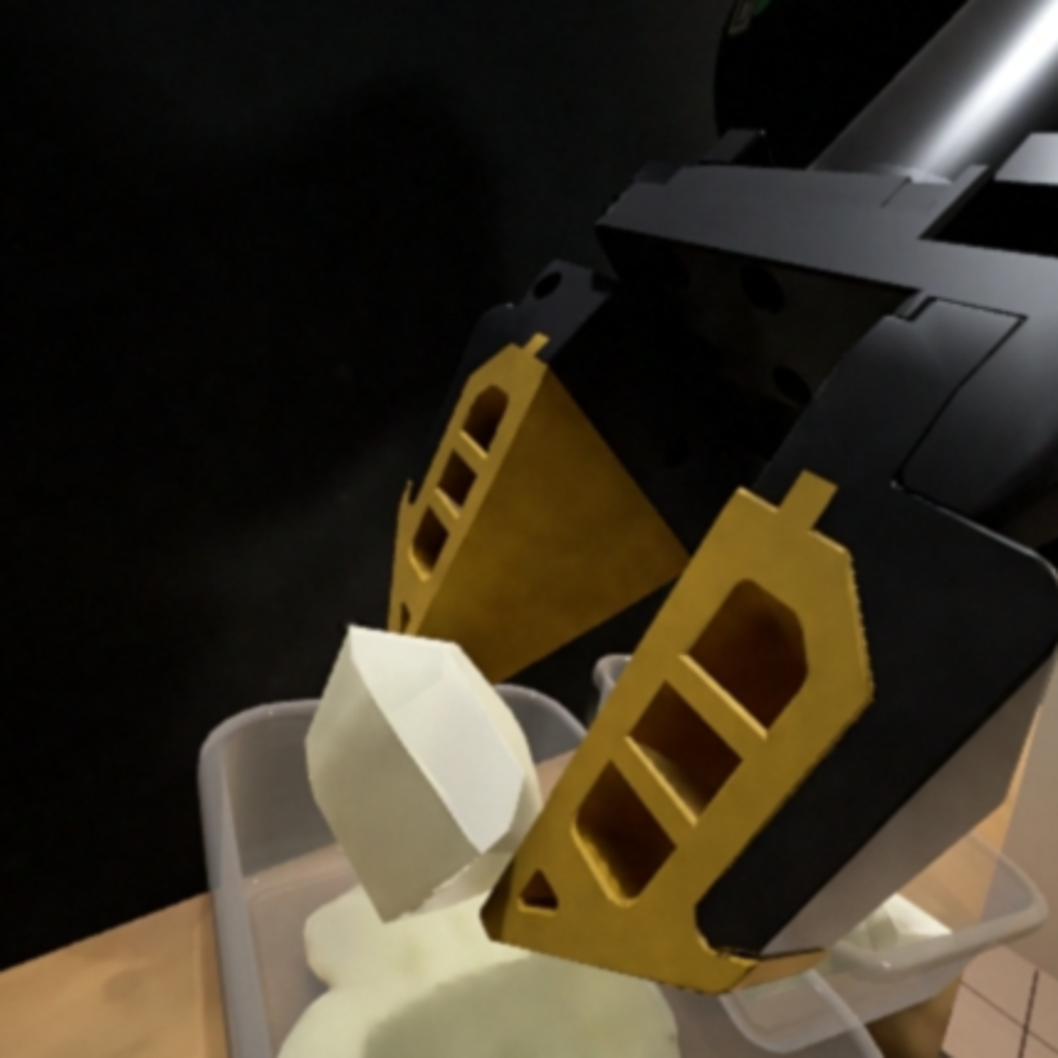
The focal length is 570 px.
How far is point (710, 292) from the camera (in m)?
0.072
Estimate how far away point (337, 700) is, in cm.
8.0
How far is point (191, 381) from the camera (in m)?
0.144
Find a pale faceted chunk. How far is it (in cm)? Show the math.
Location: (421, 713)
Endpoints: (349, 627), (482, 894)
Apparent span = √((482 − 349)² + (894 − 627)²) = 298 px
True span ≈ 4.1 cm
Depth = focal length × true span ÷ apparent span = 570 × 4.1 ÷ 298 = 7.8 cm
